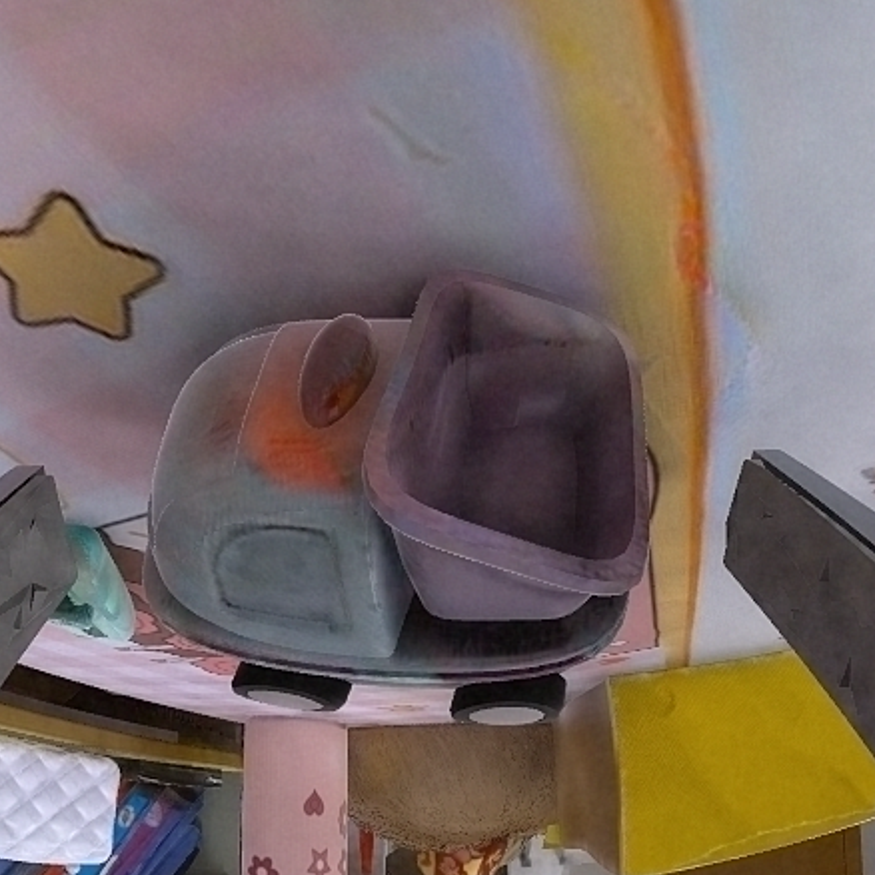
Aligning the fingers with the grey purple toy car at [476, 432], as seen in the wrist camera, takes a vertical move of 7 millimeters up.
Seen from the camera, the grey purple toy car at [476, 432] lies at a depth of 81 millimeters.
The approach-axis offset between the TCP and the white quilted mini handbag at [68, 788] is 176 millimeters.
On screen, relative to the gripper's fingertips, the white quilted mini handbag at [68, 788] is lower.
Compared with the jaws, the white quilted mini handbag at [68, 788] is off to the left.
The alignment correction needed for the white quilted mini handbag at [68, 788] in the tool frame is 214 millimeters left and 299 millimeters down.
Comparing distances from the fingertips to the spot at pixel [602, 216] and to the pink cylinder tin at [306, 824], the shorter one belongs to the spot at pixel [602, 216].
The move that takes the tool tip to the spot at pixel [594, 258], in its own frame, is 23 millimeters right, 30 millimeters up and 9 millimeters forward.
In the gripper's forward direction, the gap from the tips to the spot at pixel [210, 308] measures 14 millimeters.
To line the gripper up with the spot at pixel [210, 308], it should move 24 millimeters left and 23 millimeters up.
